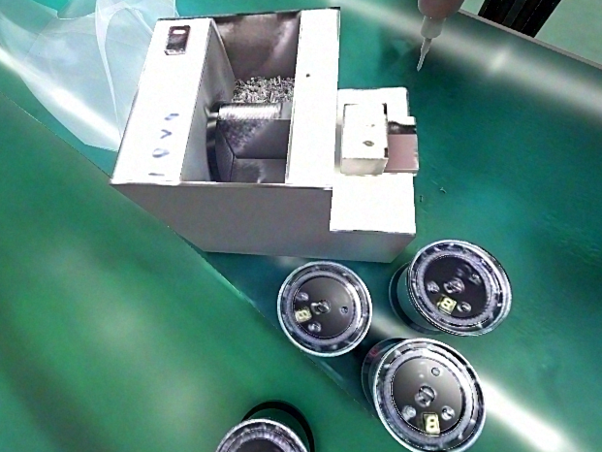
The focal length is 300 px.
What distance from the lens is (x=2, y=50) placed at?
18.27 inches

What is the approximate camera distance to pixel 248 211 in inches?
8.11

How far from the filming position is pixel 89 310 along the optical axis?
0.318 meters

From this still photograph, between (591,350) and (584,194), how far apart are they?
150 millimetres

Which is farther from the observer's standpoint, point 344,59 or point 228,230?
point 344,59

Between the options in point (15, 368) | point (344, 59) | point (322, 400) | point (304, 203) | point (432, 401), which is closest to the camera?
point (304, 203)

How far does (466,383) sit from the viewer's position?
0.213 meters

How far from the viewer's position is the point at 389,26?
420 mm

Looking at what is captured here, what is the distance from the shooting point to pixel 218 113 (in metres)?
0.217

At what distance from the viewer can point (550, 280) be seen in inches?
11.83

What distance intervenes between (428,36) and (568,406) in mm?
310

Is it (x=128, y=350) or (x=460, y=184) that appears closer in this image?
(x=128, y=350)

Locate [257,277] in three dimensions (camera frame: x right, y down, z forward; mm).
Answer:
(-47, 55, 316)

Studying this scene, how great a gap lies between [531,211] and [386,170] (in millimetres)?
183

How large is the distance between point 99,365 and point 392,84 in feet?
1.514

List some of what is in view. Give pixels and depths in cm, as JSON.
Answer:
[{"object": "dark housing", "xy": [322, 316], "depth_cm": 23.4}, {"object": "white box", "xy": [347, 199], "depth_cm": 24.4}]

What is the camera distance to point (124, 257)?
0.336 m

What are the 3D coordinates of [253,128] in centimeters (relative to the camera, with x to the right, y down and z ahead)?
(-3.5, -7.0, 21.8)
